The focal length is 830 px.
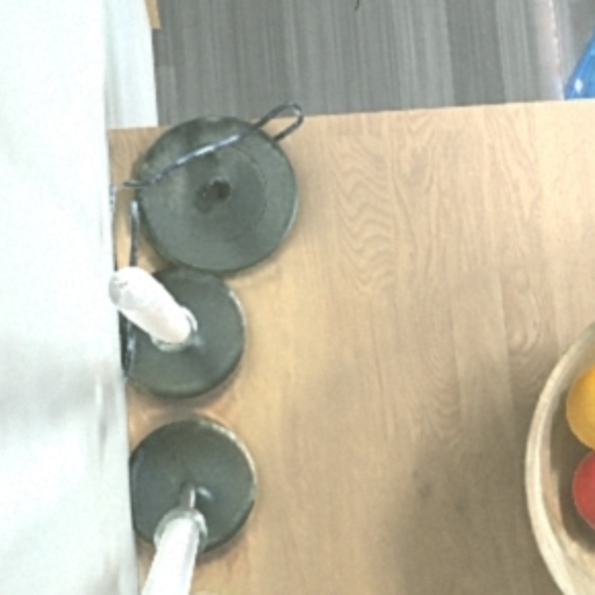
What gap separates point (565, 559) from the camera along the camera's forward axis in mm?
692

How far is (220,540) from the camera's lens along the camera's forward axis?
73.9 centimetres

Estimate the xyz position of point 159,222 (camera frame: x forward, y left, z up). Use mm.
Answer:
(736, 122, 66)

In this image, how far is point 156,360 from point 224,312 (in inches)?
2.84

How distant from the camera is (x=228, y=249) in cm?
74.0

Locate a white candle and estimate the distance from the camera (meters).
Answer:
[130,282], 0.274 meters

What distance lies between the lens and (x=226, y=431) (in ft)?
2.444

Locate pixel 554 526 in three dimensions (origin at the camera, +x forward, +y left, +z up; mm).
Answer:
(706, -222, -197)

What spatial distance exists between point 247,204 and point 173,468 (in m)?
0.242

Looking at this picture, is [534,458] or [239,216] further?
[239,216]

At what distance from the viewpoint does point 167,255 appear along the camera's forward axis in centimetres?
73.9

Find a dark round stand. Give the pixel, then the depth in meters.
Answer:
[187, 462], 0.738 meters

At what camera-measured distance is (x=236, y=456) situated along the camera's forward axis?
2.441 ft

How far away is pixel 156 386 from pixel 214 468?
0.290ft

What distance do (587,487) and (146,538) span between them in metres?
0.384

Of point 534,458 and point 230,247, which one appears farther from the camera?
point 230,247

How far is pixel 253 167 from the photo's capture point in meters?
0.746

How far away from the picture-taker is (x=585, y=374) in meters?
0.709
